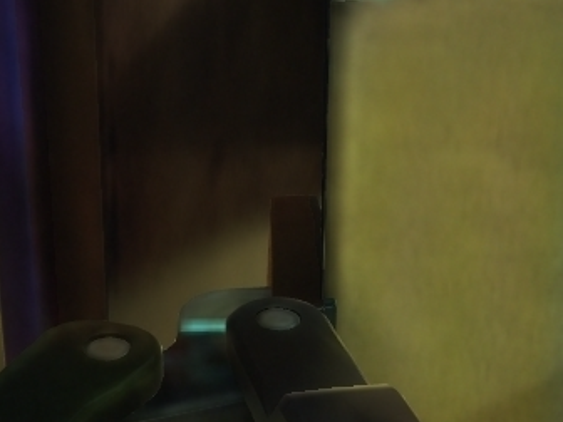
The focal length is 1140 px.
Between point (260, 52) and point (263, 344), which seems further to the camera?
point (260, 52)

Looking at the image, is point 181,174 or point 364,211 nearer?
point 364,211

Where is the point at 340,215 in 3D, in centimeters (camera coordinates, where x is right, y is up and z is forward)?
(0.7, 0.0, 13.0)

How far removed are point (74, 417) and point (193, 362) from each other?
0.074ft

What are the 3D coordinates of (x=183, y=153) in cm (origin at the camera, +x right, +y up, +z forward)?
(-1.8, 1.1, 20.9)

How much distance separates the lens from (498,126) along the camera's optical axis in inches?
4.78

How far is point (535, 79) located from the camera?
11.8 cm

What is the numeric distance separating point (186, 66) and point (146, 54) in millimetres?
14

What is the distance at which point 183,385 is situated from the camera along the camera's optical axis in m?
0.12

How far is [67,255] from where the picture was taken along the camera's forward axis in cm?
19.6

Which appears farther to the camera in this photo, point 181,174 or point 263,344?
point 181,174

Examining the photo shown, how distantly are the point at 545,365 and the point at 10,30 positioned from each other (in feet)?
0.32

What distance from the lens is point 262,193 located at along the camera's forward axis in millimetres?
244

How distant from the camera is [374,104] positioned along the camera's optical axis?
123 millimetres

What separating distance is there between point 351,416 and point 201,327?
38 millimetres

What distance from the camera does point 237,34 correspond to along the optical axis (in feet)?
0.72

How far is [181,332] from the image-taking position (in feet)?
0.44

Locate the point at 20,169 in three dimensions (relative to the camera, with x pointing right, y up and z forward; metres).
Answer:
(-0.042, 0.007, 0.186)

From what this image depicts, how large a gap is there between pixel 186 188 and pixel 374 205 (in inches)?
3.53

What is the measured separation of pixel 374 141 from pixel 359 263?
0.02m

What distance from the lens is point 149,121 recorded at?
0.20 metres
